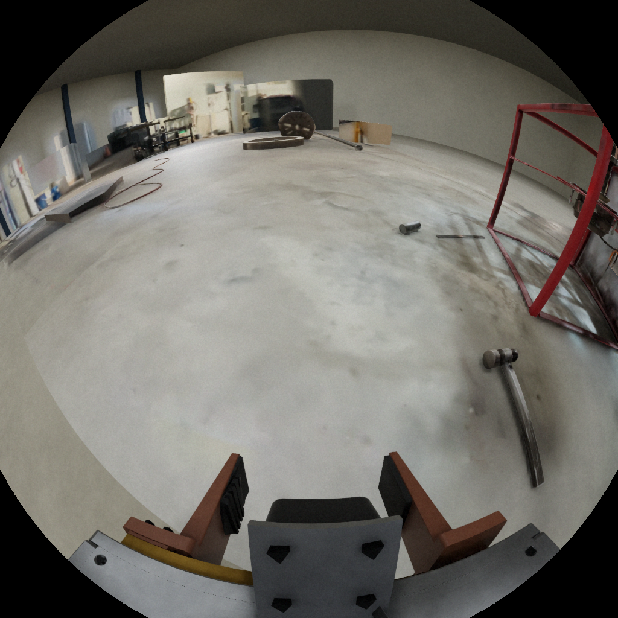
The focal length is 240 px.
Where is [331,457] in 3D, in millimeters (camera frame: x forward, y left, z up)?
(280, -30, -200)

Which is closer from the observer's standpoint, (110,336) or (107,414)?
(107,414)

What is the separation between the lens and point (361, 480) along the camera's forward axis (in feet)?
0.837

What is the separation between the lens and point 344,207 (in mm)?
856

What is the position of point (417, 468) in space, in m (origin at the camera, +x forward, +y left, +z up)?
(0.258, -0.150, -0.222)

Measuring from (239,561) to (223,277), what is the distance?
1.836 feet

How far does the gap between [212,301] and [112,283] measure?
1.305 feet

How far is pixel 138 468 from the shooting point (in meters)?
0.241

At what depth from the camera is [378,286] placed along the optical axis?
525 mm

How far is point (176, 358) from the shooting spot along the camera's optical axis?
0.390 meters

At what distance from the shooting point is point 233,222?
778 millimetres

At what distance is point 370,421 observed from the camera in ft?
1.035

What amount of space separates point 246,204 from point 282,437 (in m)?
0.888

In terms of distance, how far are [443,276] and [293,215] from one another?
535mm

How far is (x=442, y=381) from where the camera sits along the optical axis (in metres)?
0.354

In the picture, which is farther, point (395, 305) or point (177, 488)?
point (395, 305)

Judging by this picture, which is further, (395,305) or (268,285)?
(268,285)

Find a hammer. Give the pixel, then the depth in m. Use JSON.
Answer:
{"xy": [519, 401], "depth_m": 0.285}
